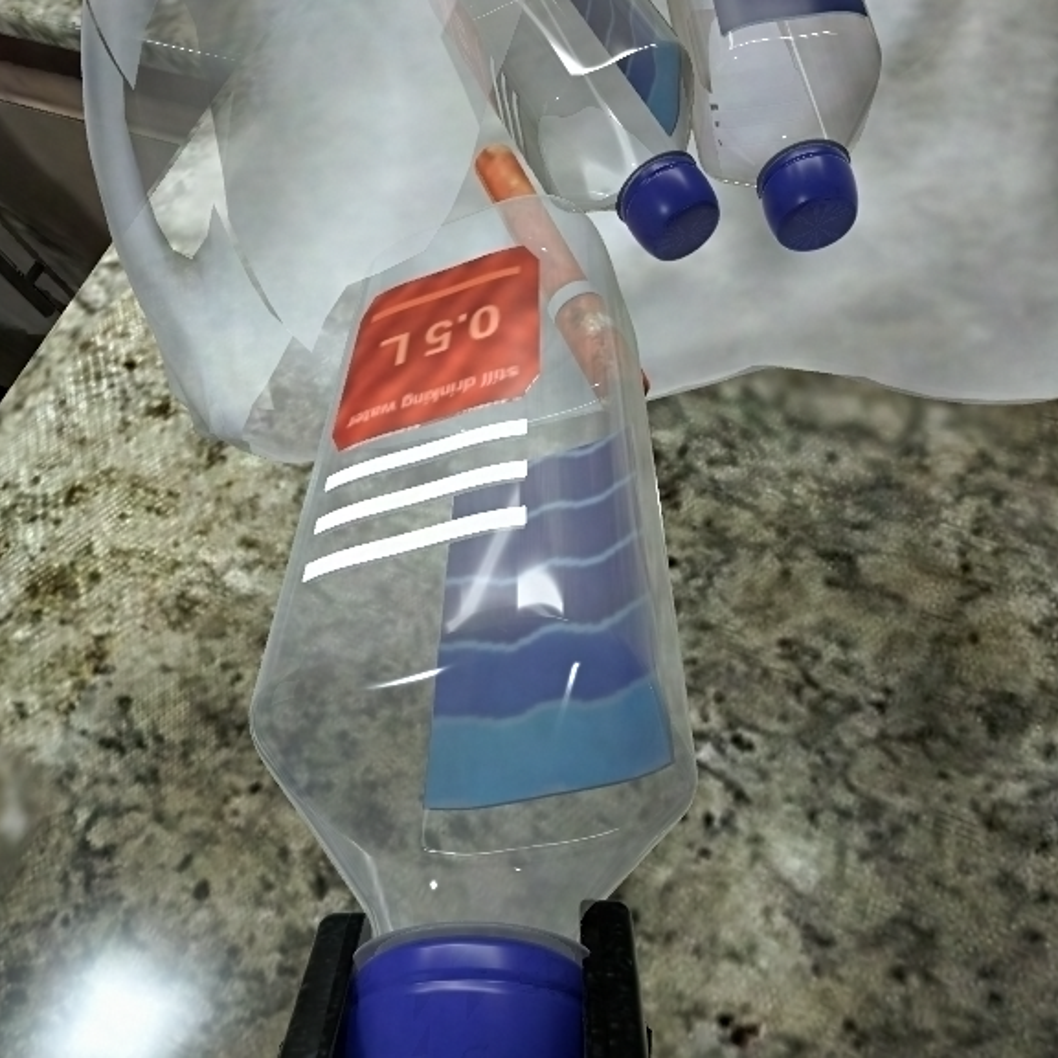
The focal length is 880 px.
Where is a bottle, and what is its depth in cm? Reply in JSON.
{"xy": [434, 524], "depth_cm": 13.1}
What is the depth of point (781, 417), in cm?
30.6
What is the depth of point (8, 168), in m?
0.664
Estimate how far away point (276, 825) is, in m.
0.270
